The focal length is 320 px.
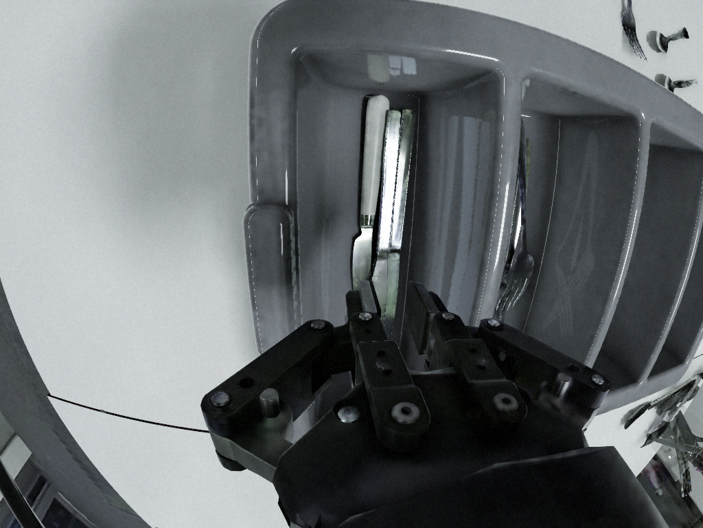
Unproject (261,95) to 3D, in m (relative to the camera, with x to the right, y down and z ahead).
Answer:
(-0.045, -0.084, 0.140)

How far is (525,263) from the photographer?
0.817ft

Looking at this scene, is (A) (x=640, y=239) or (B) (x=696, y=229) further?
(A) (x=640, y=239)

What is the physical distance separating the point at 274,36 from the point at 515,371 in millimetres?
185

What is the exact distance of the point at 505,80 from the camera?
13.9cm

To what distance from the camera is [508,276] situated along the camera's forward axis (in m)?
0.283

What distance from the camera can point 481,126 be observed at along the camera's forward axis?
167 millimetres

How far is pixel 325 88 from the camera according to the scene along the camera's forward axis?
201 millimetres

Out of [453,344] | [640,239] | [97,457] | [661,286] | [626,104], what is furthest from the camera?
[97,457]

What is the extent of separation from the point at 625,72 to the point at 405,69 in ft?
0.512

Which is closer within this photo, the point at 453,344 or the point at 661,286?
the point at 453,344

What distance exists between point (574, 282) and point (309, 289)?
22.5 cm

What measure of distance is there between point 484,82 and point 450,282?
139 millimetres

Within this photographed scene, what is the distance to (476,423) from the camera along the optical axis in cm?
6.8

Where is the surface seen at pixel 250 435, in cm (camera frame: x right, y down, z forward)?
(-2.6, 4.5, 7.2)

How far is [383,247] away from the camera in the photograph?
0.842 feet

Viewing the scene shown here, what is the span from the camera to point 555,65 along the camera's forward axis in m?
0.132
